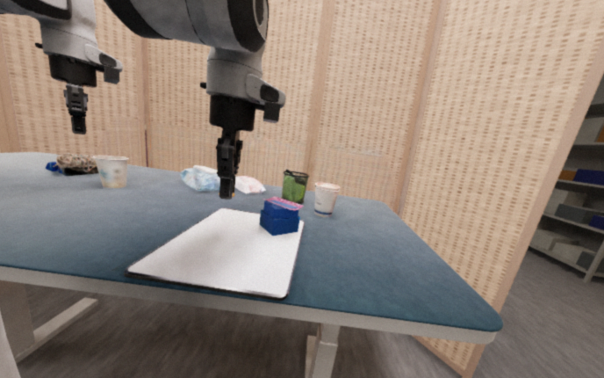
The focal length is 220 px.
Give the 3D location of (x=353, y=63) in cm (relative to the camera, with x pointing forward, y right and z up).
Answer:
(103.9, 24.3, 58.8)

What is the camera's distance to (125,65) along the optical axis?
3.884ft

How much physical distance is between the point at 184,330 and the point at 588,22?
73.32 inches

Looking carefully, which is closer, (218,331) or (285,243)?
(285,243)

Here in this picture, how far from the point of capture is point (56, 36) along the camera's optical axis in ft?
1.559

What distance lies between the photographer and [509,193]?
2.580ft

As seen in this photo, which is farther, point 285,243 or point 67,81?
point 67,81

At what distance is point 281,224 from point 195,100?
44.21 inches

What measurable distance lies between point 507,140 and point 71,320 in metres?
1.946

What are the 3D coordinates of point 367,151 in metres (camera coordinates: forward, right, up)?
(1.110, 0.335, 0.188)

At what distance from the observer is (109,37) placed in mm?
1128

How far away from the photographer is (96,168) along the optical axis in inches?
29.34

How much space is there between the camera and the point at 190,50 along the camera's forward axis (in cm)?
119.9

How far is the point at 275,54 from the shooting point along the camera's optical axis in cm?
111.8

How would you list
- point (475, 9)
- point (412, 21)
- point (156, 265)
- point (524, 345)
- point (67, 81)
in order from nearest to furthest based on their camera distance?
point (156, 265)
point (67, 81)
point (475, 9)
point (412, 21)
point (524, 345)

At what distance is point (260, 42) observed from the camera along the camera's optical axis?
0.307 meters

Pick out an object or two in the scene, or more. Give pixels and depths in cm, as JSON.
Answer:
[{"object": "whiteboard", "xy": [240, 248], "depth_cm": 38.8}, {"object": "blue block", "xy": [288, 221], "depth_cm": 46.9}, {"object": "light blue wet wipes pack", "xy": [210, 177], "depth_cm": 74.4}, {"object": "green pen holder", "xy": [298, 181], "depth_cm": 71.6}, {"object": "paper cup", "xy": [113, 166], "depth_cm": 61.2}]

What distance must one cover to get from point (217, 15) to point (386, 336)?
4.633 ft
